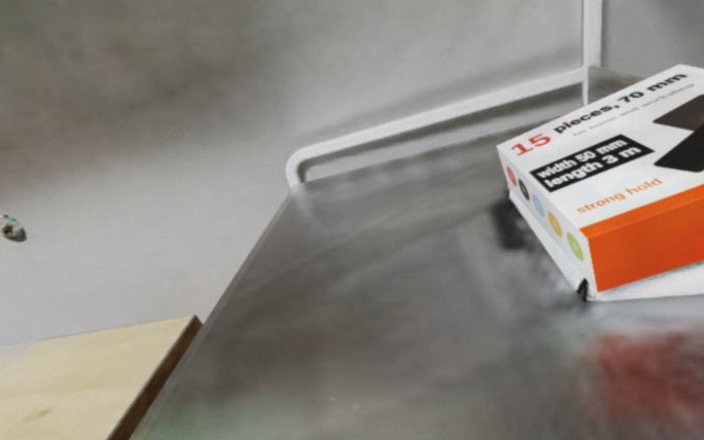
> From where this photo was taken, how far away is point (618, 243)?
Somewhere near 208mm.
> Depth difference? point (57, 408) vs. point (519, 391).
118mm more distance.
> Find the distance between point (487, 182) and the camera.
Its depth is about 457mm.
> I'm wondering how far point (519, 391) is from point (487, 182).
Roughly 300mm.
> Q: distance between point (618, 243) and point (694, 203)?
~42mm
> What's the camera depth reading for point (335, 300)?
Point (335, 300) sits about 346mm away.
